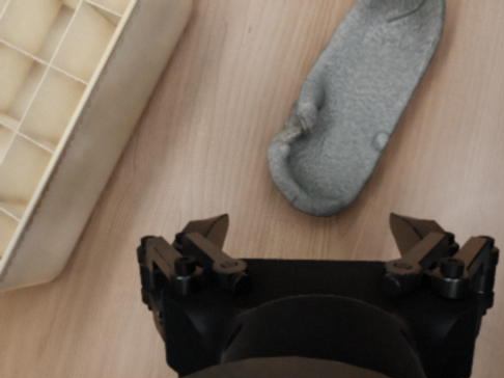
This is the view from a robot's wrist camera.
> side-to-side offset of pixel x=92, y=246 from fingertips
[cm] Answer in a sentence.
Measured left/right from the fingertips, pixel x=92, y=246 sits 17.6 centimetres to the left.
> side-to-side offset of pixel x=362, y=17 from fingertips
[cm] Answer in a sentence.
Measured left/right from the fingertips, pixel x=362, y=17 sits 3.8 centimetres to the right.
> side-to-side offset of pixel x=46, y=178 from fingertips
[cm] Answer in a sentence.
Measured left/right from the fingertips, pixel x=46, y=178 sits 17.2 centimetres to the left.
> How far ahead of your fingertips is pixel x=92, y=246, counting only the way the gripper faces (cm)? Answer in a sentence.
Measured along the approach axis, the fingertips are short of pixel x=92, y=246 by 9.3 centimetres.
